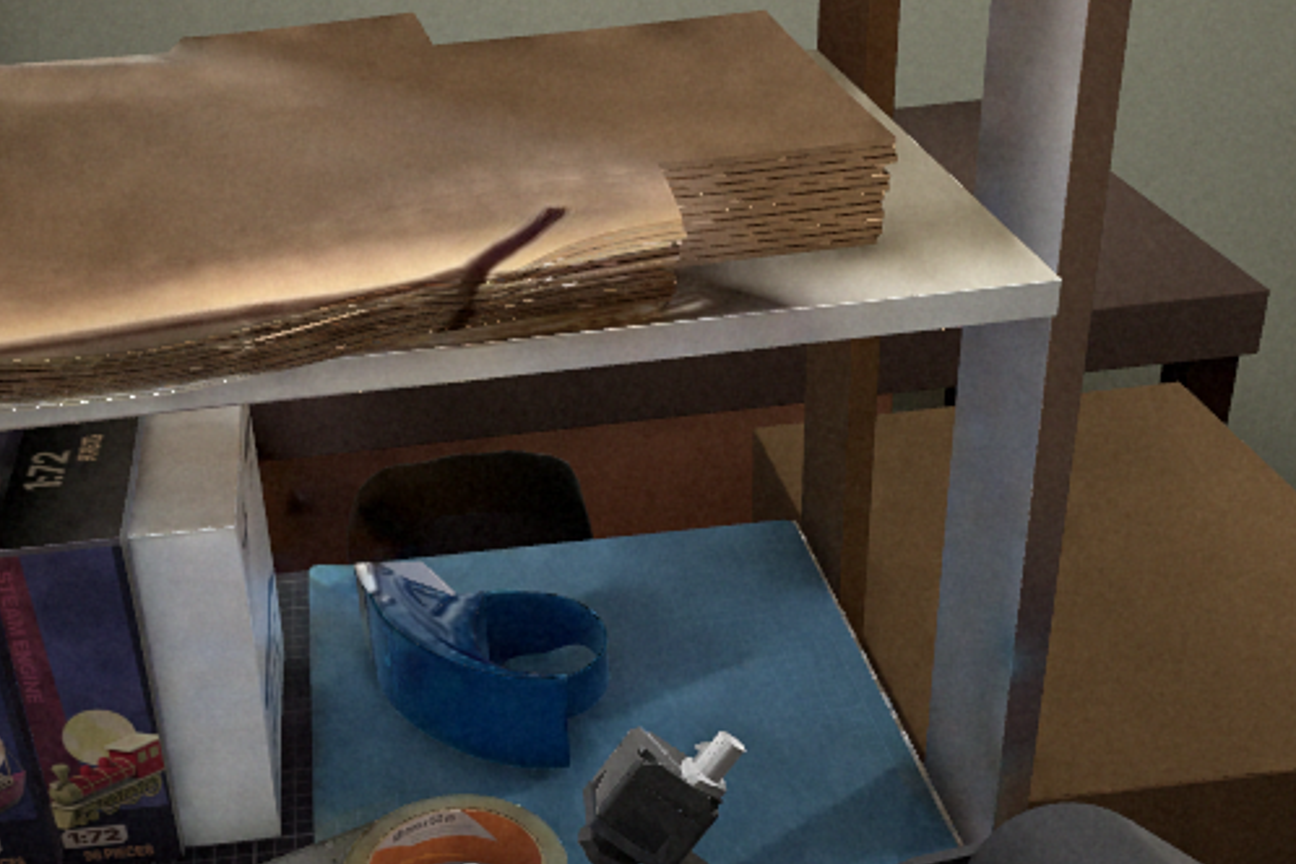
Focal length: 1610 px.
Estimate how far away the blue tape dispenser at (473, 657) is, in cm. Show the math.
Actual size ≈ 8.8 cm
Edges: (452, 747), (489, 591)
Apparent size = √((489 − 452)² + (747 − 591)²) = 160 px
Depth = focal length × actual size / apparent size = 1610 × 8.8 / 160 = 88.6 cm
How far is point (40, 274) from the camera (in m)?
0.59
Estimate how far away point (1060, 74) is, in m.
0.57
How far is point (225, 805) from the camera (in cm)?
78.7
